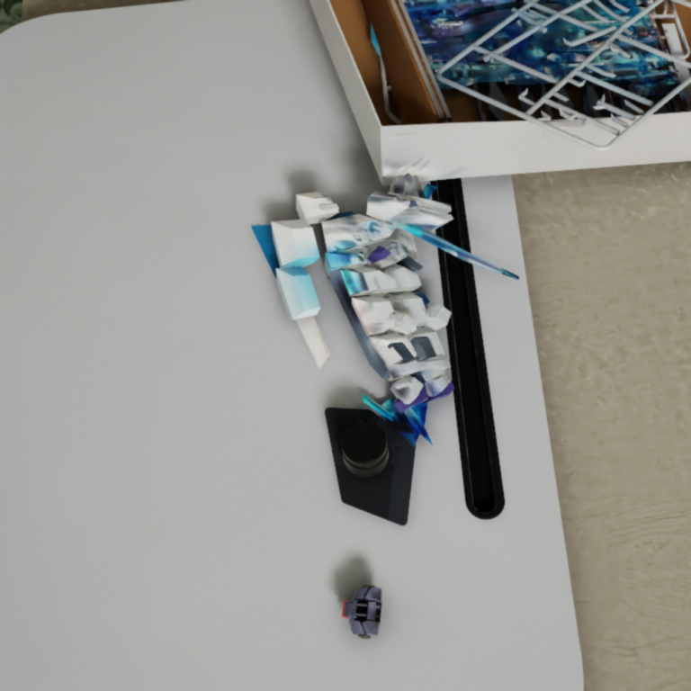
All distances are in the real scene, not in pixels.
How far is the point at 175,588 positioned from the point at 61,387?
0.537 feet

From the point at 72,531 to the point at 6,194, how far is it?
0.262m

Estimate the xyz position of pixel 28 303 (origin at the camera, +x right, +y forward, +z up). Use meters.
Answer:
(-0.224, 0.872, 0.030)

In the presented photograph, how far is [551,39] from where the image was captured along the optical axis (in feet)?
2.984

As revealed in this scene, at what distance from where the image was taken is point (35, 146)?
92.1cm

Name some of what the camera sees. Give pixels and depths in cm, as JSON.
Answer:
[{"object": "black cylinder", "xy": [372, 442], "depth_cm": 78.4}, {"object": "white model kit runner", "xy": [564, 109], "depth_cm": 81.2}]

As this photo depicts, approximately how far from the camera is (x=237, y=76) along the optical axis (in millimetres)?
934

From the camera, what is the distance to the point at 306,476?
812 mm

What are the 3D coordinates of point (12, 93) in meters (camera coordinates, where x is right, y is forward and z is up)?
(-0.254, 0.940, 0.192)

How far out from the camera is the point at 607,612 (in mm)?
794

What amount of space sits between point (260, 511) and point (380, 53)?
1.112ft

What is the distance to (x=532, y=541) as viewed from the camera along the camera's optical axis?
0.787 meters

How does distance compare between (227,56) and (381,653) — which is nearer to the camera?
(381,653)

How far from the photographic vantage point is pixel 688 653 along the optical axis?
0.782 meters

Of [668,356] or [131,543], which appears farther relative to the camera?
[668,356]

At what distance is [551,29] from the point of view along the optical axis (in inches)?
35.93

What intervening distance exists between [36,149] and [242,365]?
0.238 meters
